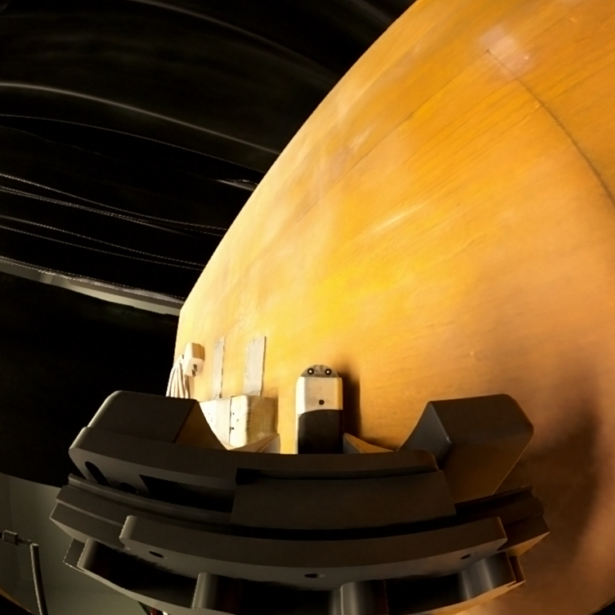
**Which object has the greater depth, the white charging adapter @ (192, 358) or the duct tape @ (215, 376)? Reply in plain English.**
For the white charging adapter @ (192, 358) versus the duct tape @ (215, 376), the deeper object is the white charging adapter.

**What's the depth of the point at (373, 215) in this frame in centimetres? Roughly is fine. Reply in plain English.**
Seen from the camera, the point at (373, 215) lies at a depth of 18 cm.

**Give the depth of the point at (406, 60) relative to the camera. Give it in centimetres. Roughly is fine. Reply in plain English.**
In camera coordinates, the point at (406, 60) has a depth of 17 cm.

